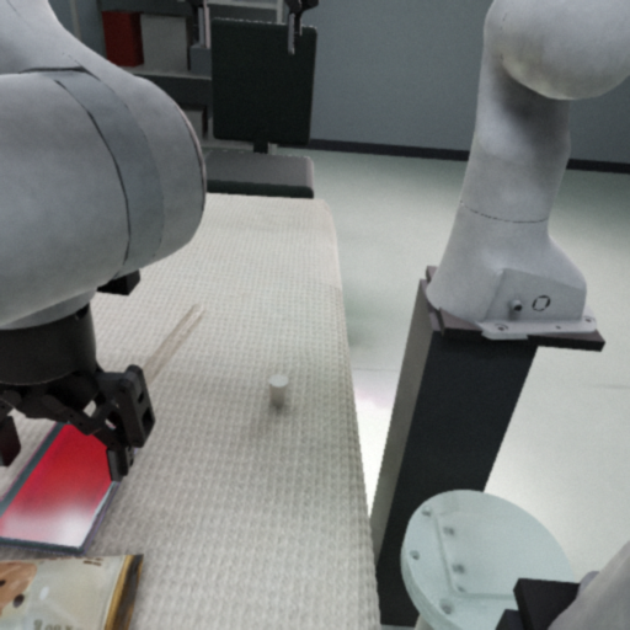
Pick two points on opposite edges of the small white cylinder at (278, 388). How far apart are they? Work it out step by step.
Actual size ≈ 3.2 cm
Edge pixels: (278, 374), (278, 405)
Size in pixels = 405 − 374 = 31 px
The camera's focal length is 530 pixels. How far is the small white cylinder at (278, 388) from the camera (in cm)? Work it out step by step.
Depth = focal length × actual size ÷ size in pixels = 530 × 3.2 ÷ 31 = 54.7 cm
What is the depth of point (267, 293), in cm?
73.1
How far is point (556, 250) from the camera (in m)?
0.666
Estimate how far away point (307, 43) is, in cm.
199.0
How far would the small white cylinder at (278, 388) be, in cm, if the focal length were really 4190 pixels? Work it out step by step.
Depth = focal length × actual size ÷ size in pixels = 4190 × 3.2 ÷ 31 = 432.5 cm
